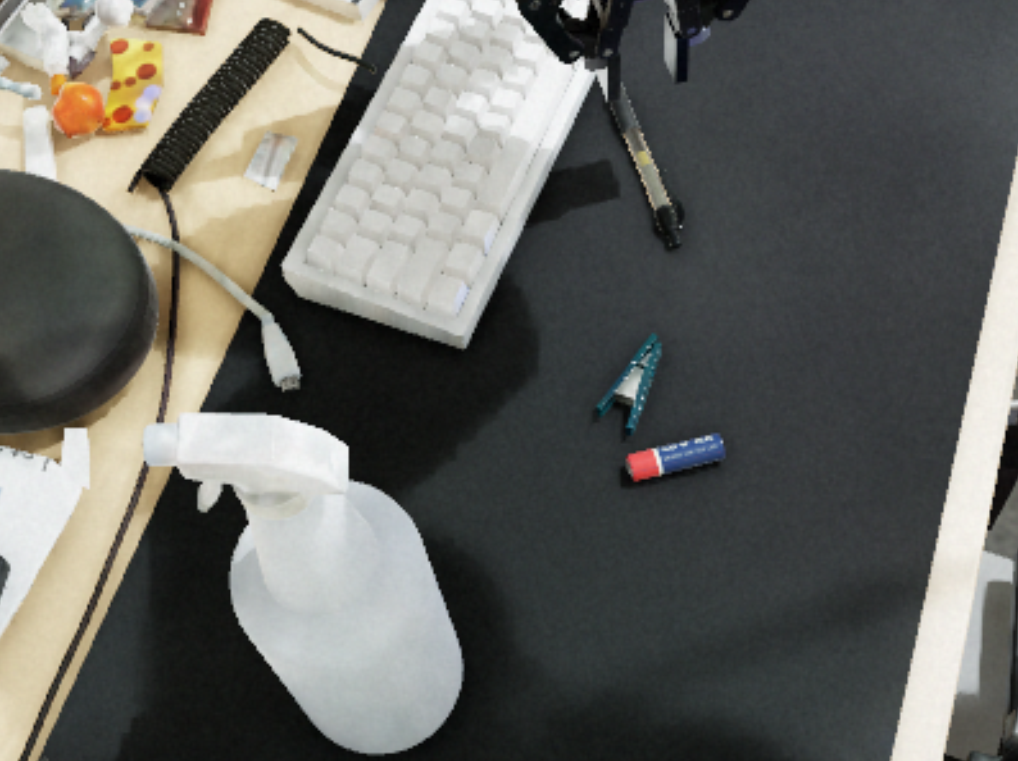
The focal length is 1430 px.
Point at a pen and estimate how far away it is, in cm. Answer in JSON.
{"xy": [655, 183], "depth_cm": 84.6}
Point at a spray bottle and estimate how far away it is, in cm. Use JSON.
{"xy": [391, 664], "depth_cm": 61.2}
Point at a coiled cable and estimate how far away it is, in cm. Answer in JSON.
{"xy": [273, 42], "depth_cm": 95.4}
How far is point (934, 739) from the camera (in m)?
0.679
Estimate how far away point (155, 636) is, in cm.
77.9
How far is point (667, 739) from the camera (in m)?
0.700
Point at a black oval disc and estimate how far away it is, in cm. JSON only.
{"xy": [6, 267], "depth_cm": 85.5}
